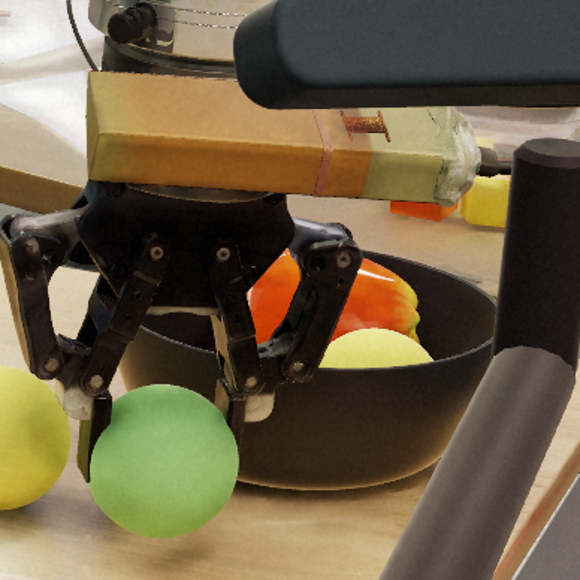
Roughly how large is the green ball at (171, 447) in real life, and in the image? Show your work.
Physical span ≈ 6.0 cm
Edge pixels: (136, 533), (195, 391)
Apparent span = √((195 - 136)² + (533 - 391)²) = 154 px
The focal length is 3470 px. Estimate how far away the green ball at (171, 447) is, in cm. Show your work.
Distance = focal length · physical span / apparent span = 3470 · 6.0 / 154 = 135.2 cm
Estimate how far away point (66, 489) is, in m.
1.442
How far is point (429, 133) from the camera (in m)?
1.238
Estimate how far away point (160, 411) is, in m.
1.335
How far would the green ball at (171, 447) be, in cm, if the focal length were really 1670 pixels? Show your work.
Distance = focal length · physical span / apparent span = 1670 · 6.0 / 154 = 65.1 cm
